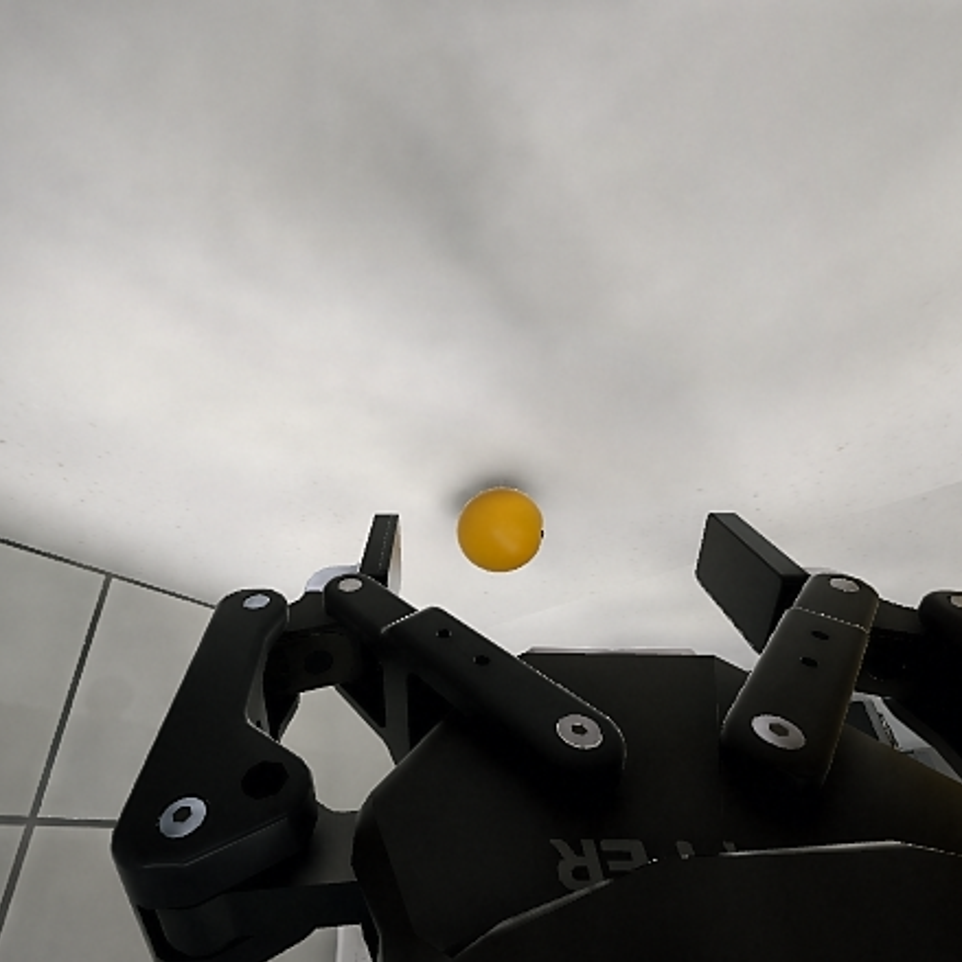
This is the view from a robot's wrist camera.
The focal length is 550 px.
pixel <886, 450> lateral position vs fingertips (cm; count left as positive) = -26.6
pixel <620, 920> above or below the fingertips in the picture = below
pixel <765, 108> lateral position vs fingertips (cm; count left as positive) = -8.4
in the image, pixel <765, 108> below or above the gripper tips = above
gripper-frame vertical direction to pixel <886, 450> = down
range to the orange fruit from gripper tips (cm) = 19.0
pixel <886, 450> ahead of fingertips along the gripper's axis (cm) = 20.7
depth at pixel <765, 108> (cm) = 19.6
